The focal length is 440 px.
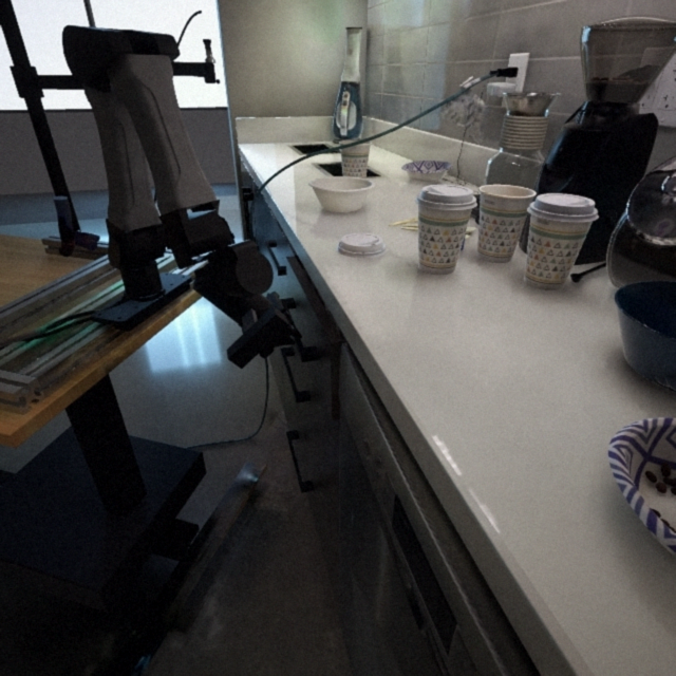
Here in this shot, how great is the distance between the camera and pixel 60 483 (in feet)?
4.040

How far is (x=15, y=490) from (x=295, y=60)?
1.884 metres

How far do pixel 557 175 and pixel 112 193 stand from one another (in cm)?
70.2

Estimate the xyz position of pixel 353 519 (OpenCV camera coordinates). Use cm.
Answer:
(2.3, 27.3, 66.3)

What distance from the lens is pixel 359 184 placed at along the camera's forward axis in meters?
1.072

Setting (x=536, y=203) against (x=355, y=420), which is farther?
(x=536, y=203)

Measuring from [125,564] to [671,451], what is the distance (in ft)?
3.736

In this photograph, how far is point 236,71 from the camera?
185.1cm

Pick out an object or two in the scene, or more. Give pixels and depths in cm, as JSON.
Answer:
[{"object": "white cup lid", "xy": [353, 247], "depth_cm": 76.9}, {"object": "blue patterned bowl", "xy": [642, 437], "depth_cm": 34.5}, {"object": "open paper cup", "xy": [496, 241], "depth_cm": 72.7}]

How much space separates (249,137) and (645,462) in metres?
2.011

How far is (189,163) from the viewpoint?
0.572 meters

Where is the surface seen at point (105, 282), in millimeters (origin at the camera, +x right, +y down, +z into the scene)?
(-512, -122, 968)

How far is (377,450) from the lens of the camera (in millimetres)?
481

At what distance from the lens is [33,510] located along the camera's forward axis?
1.155 meters

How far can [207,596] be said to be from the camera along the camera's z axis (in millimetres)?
1120

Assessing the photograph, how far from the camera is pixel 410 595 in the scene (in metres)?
0.445

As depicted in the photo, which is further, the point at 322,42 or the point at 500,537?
the point at 322,42

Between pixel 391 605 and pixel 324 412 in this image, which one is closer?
pixel 391 605
